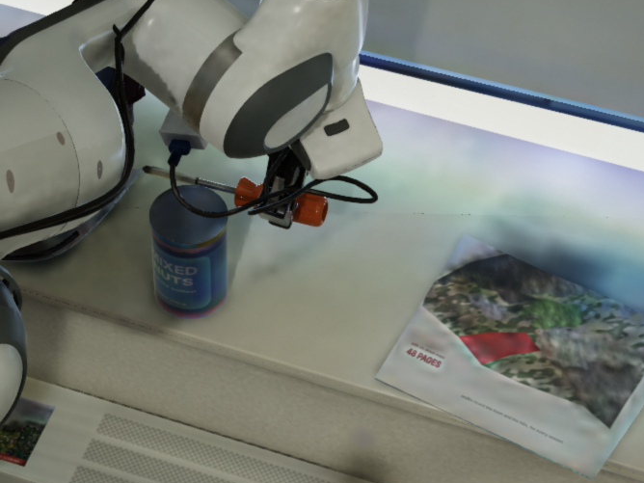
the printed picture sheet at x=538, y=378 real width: 0.24 m
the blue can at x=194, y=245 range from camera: 1.57 m
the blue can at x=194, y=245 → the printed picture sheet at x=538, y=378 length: 0.35 m
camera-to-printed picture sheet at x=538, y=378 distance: 1.64 m
